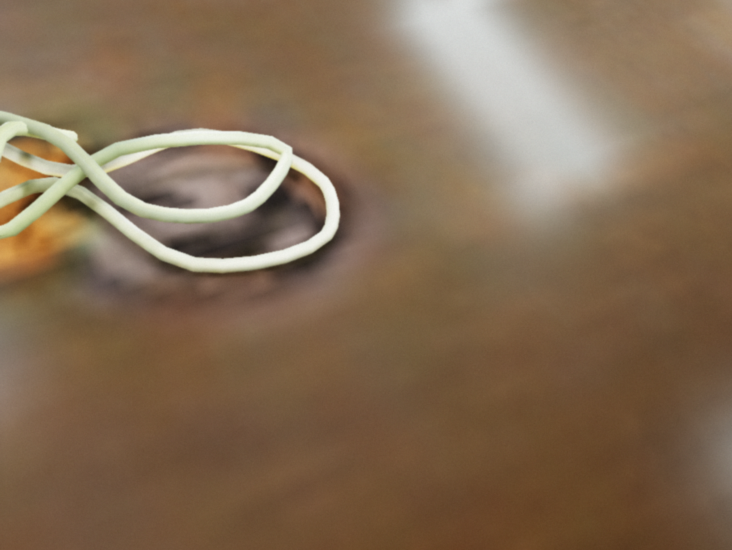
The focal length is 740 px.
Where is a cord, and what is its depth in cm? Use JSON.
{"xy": [104, 158], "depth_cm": 24.7}
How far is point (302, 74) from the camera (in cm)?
33.2
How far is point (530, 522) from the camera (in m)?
0.22
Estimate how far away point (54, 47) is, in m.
0.32
